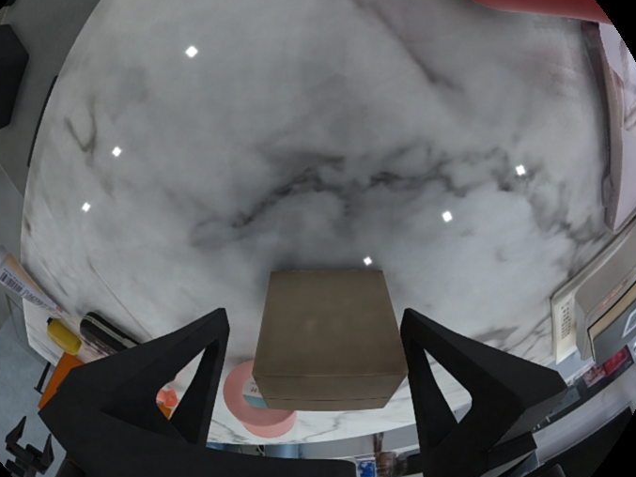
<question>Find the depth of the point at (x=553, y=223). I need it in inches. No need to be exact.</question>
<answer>4 inches</answer>
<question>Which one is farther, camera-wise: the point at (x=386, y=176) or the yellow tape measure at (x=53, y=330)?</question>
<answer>the yellow tape measure at (x=53, y=330)</answer>
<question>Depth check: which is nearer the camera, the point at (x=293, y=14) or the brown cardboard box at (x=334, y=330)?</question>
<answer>the point at (x=293, y=14)</answer>
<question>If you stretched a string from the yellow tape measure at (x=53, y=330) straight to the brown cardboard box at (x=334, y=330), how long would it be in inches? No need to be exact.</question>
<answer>13 inches</answer>
